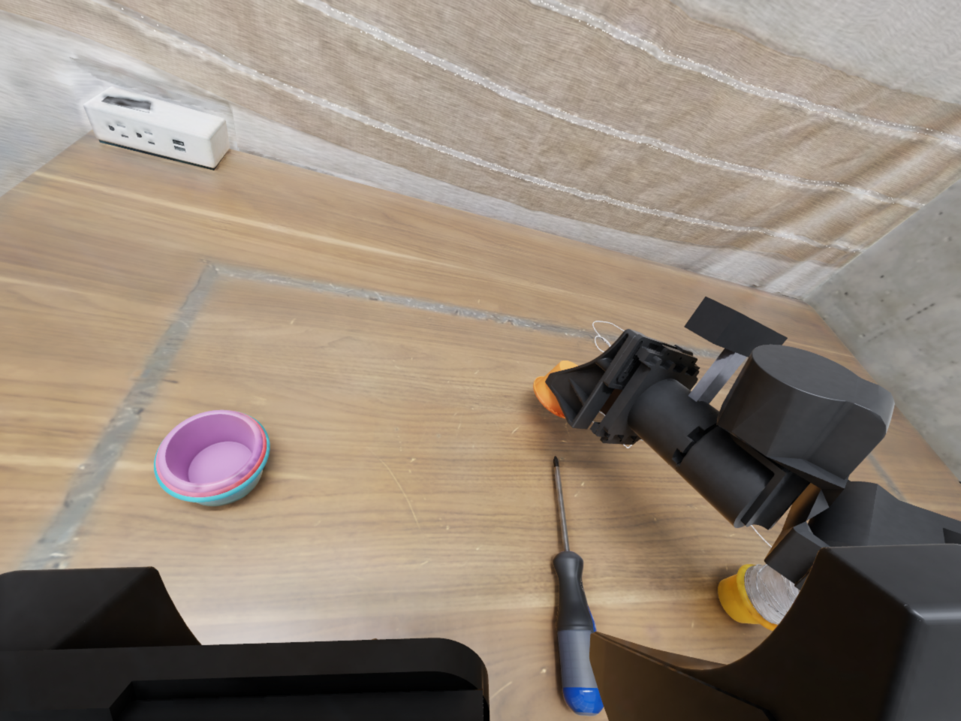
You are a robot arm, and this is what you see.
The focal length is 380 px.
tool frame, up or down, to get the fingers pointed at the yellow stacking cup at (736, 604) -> down
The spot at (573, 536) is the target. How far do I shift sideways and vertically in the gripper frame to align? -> 98 mm right / 135 mm down
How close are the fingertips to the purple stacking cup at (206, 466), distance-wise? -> approx. 289 mm
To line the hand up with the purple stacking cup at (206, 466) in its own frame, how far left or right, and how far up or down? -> 224 mm left / 25 mm down
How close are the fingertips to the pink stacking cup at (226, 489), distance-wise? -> approx. 236 mm
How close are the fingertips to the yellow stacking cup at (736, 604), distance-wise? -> approx. 384 mm
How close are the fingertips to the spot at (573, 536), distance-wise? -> approx. 287 mm
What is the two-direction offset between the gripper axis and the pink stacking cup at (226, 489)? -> 185 mm left / 24 mm down
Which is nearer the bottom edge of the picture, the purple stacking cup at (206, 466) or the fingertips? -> the fingertips
